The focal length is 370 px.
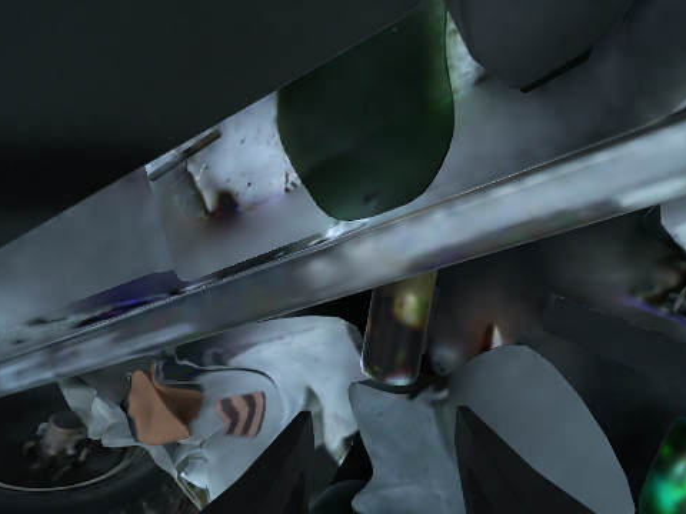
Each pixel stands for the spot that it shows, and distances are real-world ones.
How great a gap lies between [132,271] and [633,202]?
0.888 ft

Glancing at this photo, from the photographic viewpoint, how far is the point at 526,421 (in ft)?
0.398

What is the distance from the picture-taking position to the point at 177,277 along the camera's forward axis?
0.267m

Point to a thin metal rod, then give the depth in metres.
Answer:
(205, 140), 0.252 metres

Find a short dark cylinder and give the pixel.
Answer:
[393, 333]

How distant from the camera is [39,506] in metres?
0.863

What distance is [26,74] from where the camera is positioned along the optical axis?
83 mm

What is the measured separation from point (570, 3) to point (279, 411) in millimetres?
199

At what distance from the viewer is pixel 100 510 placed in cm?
89.4

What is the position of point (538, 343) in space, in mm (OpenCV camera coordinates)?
(97, 43, 171)

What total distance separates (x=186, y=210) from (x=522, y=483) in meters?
0.256

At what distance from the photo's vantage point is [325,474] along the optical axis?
0.161 meters

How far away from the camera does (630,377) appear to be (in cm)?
15.4

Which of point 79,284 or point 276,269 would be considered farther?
point 79,284

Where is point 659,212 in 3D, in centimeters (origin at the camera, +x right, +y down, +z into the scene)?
(9.5, -1.4, 9.9)

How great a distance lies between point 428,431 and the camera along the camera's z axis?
0.135m

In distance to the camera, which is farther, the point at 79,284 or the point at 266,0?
the point at 79,284

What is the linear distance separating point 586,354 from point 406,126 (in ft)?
0.484
